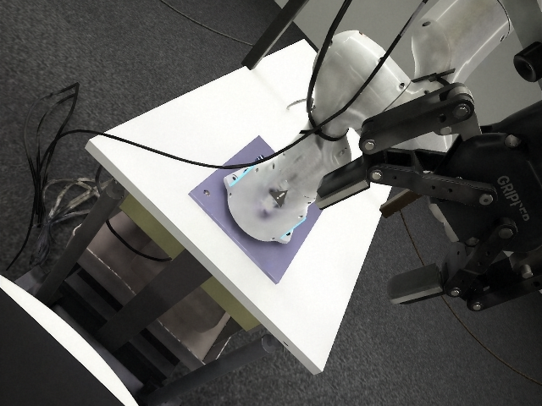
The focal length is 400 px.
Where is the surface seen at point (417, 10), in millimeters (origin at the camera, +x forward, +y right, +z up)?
(485, 179, 235)

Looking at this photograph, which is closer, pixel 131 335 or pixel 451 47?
pixel 451 47

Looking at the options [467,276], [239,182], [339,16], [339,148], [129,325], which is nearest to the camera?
[467,276]

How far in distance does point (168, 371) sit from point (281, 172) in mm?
856

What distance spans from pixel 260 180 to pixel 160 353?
31.22 inches

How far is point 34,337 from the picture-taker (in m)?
0.51

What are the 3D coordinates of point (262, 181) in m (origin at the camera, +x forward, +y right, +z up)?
(0.732, -0.015, 0.040)

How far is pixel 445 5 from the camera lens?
56.7 cm

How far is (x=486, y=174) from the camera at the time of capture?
8.33 inches

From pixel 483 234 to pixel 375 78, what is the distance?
385 mm

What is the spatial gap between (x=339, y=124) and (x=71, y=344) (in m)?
0.49

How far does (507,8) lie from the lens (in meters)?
0.25

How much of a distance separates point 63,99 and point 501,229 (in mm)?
1787

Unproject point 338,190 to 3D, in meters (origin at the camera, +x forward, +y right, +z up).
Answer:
(0.244, 0.041, 0.008)

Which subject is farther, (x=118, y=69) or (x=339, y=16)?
(x=118, y=69)

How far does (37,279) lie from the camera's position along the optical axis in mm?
1149

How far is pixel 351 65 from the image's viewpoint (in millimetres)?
560

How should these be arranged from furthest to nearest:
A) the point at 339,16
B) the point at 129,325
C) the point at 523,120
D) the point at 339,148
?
the point at 129,325, the point at 339,148, the point at 339,16, the point at 523,120

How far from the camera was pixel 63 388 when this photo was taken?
50.1 centimetres

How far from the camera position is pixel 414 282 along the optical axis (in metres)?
0.28

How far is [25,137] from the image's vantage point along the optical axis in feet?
4.78

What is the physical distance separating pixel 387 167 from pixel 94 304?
1.19 metres

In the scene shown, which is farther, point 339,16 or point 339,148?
point 339,148
